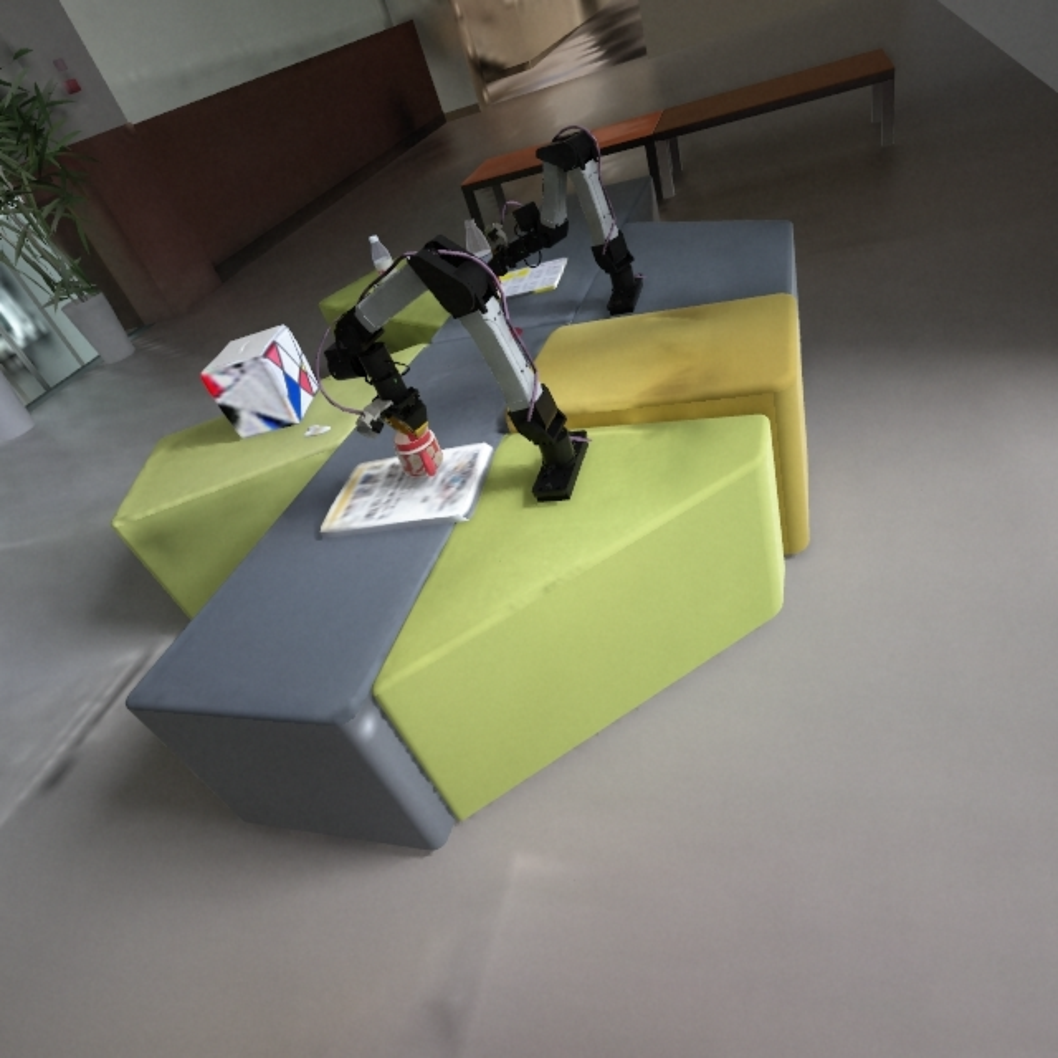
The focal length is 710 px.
* **the white patterned box breadth:** 0.3 m.
* **the white book near x=369, y=491 → the white patterned box near x=283, y=384 length:** 0.6 m.
* **the white book near x=369, y=491 vs the white patterned box nearer:** The white book.
